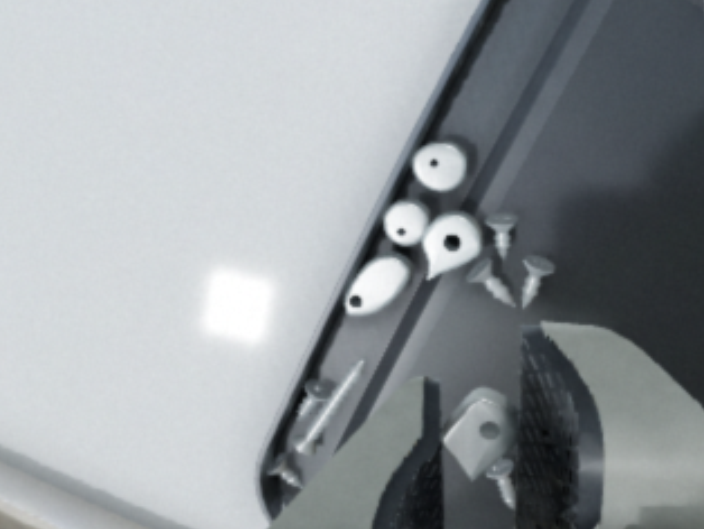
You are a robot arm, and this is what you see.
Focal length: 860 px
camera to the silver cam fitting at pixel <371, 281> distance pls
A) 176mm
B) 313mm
A

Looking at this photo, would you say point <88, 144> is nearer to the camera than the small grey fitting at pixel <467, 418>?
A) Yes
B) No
B

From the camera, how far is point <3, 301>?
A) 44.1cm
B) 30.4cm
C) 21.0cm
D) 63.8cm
C

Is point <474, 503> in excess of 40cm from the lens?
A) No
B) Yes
A

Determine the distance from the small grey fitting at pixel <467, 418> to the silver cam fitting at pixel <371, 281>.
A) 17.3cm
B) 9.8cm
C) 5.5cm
C

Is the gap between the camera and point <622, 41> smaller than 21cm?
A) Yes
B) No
A

